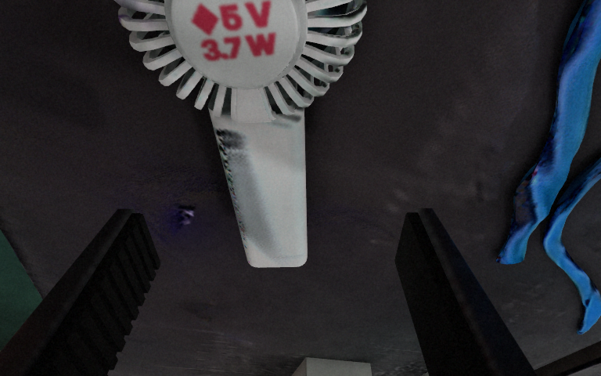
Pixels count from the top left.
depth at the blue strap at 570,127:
13 centimetres
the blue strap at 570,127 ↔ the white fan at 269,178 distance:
12 centimetres
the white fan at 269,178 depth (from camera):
11 centimetres
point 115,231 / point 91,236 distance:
12 centimetres
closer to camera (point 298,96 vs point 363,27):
point 298,96
